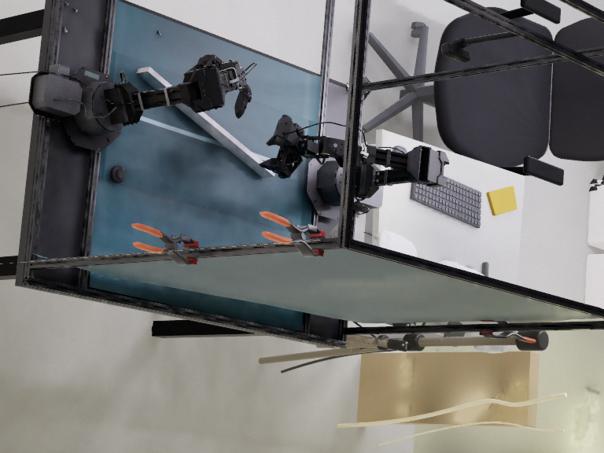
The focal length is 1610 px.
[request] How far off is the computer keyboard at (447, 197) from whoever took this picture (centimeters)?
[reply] 522 centimeters
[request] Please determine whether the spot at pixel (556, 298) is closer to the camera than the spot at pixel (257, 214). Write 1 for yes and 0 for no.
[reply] 1
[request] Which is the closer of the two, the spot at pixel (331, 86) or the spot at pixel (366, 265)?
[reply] the spot at pixel (366, 265)
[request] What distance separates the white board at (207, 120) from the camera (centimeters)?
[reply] 436 centimeters
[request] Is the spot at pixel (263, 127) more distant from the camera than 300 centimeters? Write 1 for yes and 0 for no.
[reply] 1
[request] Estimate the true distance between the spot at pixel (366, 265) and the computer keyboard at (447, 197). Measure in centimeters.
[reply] 170 centimeters
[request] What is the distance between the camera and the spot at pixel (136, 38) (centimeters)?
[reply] 424 centimeters
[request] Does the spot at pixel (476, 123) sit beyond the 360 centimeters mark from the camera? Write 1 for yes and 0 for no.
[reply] 1
